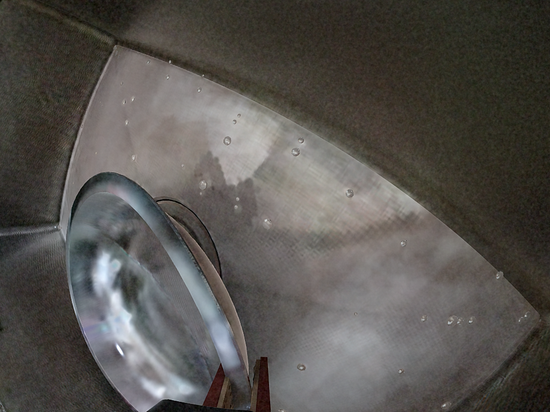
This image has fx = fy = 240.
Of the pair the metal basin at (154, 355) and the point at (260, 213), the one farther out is the metal basin at (154, 355).
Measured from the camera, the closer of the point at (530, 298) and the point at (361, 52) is the point at (361, 52).
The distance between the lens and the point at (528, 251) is 0.06 m.
